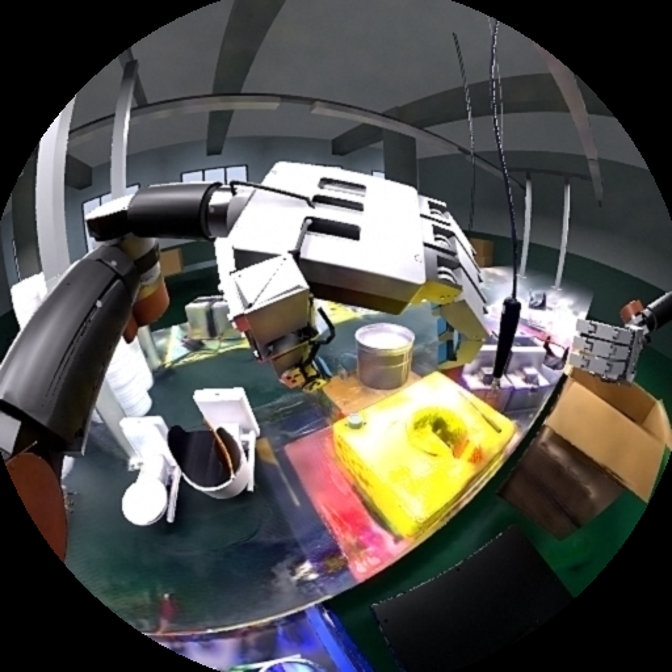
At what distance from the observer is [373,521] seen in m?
0.307

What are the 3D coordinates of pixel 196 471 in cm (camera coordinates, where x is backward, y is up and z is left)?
(-28.3, -20.2, 20.8)

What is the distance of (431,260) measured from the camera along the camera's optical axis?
0.440 feet

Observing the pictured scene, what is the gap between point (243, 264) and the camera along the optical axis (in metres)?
0.129

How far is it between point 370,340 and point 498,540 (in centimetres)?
75.4

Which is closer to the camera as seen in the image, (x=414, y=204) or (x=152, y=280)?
(x=414, y=204)

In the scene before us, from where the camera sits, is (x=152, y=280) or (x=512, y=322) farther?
(x=512, y=322)

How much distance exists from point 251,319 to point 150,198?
142mm

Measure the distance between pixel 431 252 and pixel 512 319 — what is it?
1.134ft

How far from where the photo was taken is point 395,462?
1.072 ft

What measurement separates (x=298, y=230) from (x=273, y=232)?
0.014 m

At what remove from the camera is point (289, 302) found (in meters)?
0.105

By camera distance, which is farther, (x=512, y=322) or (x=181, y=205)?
(x=512, y=322)

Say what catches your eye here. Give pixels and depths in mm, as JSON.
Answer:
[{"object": "yellow block", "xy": [393, 429], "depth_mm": 387}, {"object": "white compartment holder", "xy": [530, 362], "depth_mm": 479}, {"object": "grease tub", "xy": [393, 344], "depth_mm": 556}]

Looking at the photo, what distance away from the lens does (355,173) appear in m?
0.158

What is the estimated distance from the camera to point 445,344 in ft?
0.786

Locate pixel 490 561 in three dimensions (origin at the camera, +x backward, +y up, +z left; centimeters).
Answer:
(-38.9, -65.5, -44.9)

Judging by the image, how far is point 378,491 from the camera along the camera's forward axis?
12.10 inches
